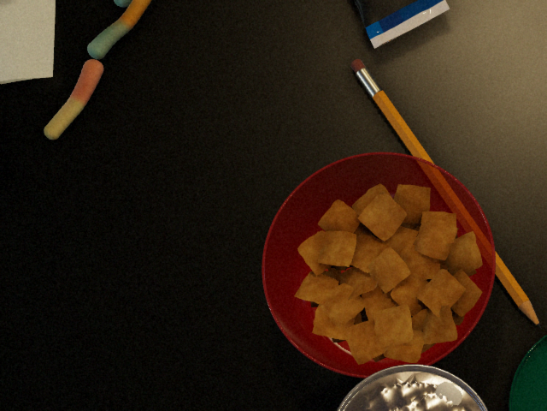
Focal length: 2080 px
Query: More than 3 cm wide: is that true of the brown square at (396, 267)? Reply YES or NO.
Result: NO
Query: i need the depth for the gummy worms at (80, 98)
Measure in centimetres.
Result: 116.9
